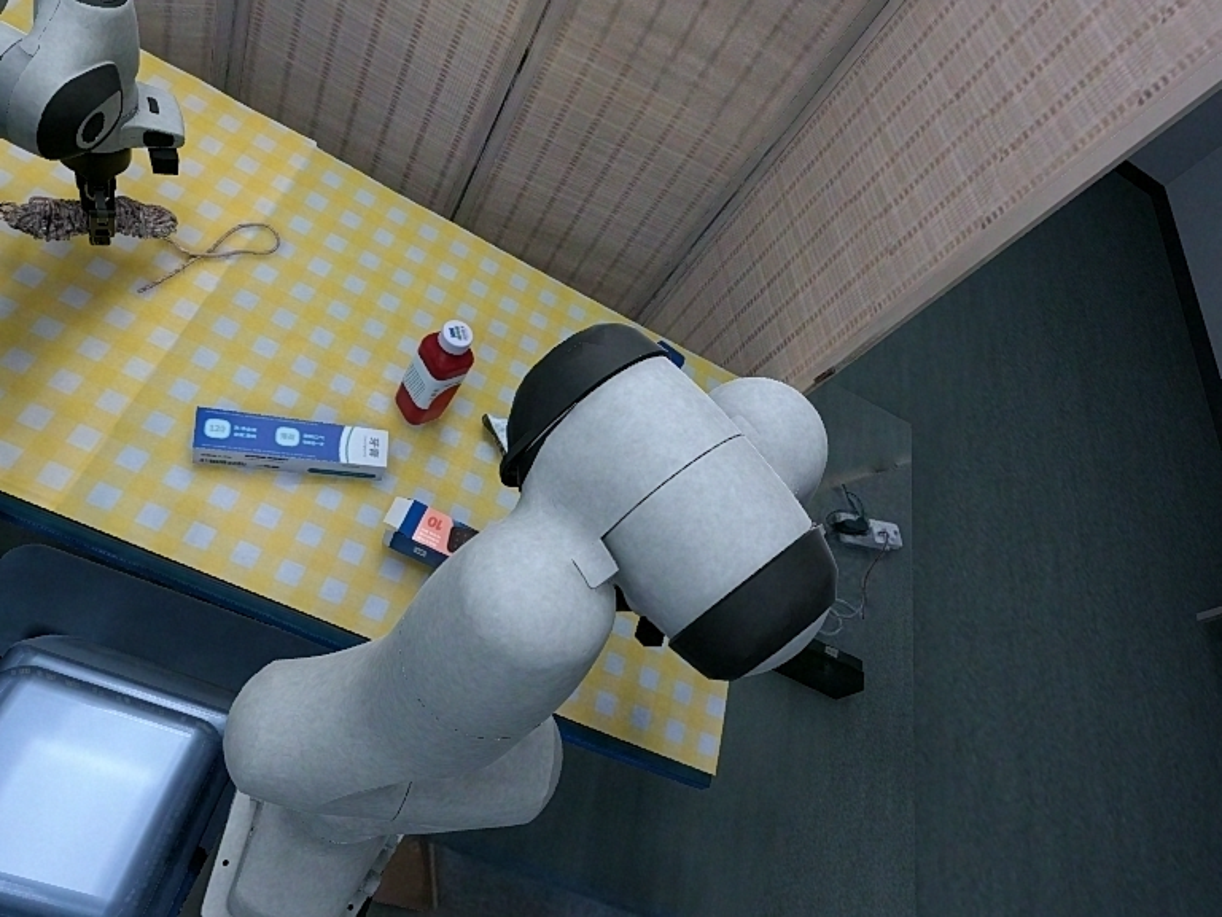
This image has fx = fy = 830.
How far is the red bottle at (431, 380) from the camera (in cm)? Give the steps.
Real size ≈ 7.0 cm
Edges: (408, 367), (454, 394)
Size in the image = sqrt((454 - 408)^2 + (394 - 367)^2) = 53 px
Distance from the camera = focal length * real size / size in the image = 830 * 7.0 / 53 = 109.6 cm
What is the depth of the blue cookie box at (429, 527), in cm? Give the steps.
Real size ≈ 6.7 cm
Edges: (415, 558), (438, 511)
Size in the image = sqrt((438 - 415)^2 + (558 - 511)^2) = 52 px
Distance from the camera = focal length * real size / size in the image = 830 * 6.7 / 52 = 106.9 cm
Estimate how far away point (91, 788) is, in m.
0.809
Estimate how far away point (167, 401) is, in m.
1.042
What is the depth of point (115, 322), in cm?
105.7
